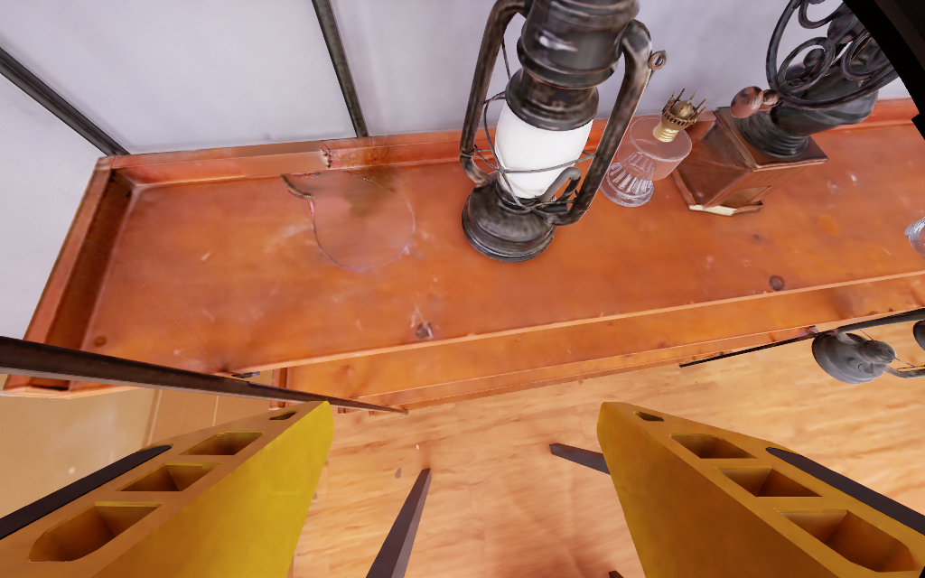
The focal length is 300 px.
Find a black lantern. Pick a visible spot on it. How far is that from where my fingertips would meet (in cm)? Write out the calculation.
Where the fingertips would meet: pixel (463, 416), depth ≈ 9.3 cm
Black lantern: pixel (540, 111), depth ≈ 20.8 cm
Ahead = object depth - fingertip depth = 20.8 - 9.3 = 11.5 cm
Right of the fingertips ≈ 5.4 cm
Down from the fingertips ≈ -16.2 cm
Total distance = √(ahead² + right² + down²) = √(11.5² + 5.4² + (-16.2)²) = 20.6 cm
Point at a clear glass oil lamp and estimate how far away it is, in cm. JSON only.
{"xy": [641, 157], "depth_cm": 32.7}
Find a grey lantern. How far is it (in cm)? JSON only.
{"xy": [854, 356], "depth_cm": 76.3}
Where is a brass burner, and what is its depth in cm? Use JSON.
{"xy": [680, 116], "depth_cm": 29.8}
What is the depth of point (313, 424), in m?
0.084
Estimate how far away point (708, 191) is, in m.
0.370
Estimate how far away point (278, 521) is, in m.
0.069
